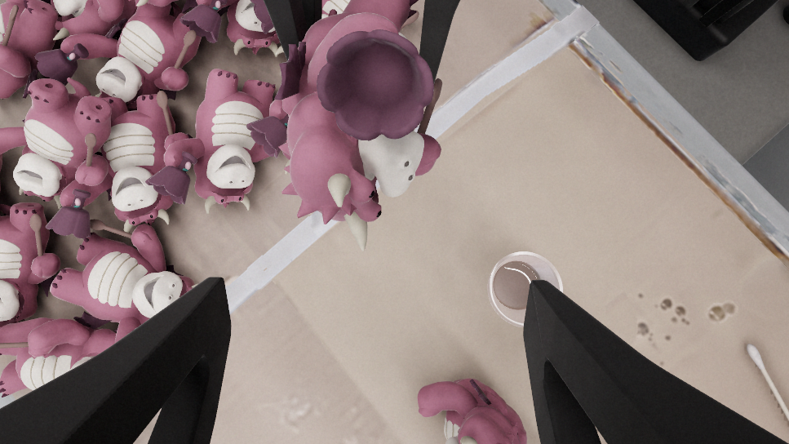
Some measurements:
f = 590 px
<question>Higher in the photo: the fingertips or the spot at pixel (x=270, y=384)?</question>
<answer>the fingertips</answer>
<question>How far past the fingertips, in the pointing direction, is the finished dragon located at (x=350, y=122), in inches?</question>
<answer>0.8 inches</answer>
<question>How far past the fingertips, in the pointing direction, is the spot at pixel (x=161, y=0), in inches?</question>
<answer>9.0 inches</answer>
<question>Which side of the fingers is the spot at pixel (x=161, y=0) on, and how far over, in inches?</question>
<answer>left: 4.7 inches</answer>
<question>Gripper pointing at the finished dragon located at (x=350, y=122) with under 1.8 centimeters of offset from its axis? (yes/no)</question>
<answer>no</answer>
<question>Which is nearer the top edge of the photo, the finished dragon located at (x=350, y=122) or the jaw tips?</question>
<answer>the finished dragon located at (x=350, y=122)</answer>
